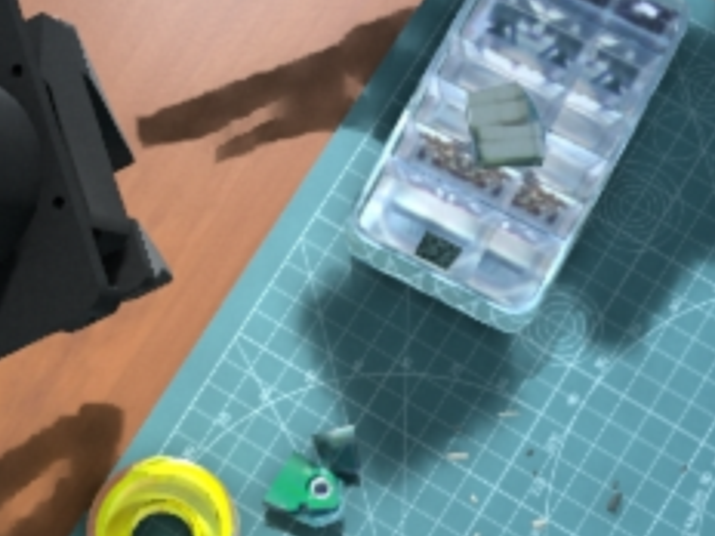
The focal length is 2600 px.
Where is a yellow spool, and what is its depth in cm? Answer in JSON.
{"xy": [106, 525], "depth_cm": 85.2}
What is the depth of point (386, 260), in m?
0.870
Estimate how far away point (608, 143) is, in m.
0.888
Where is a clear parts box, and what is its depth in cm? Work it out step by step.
Pixel: (553, 38)
Edges: (422, 75), (610, 174)
Apparent size = √((610 - 422)² + (174 - 75)²) = 212 px
Physical size ≈ 7.1 cm
Depth = focal length · physical size / apparent size = 2600 · 7.1 / 212 = 87.1 cm
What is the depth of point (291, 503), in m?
0.854
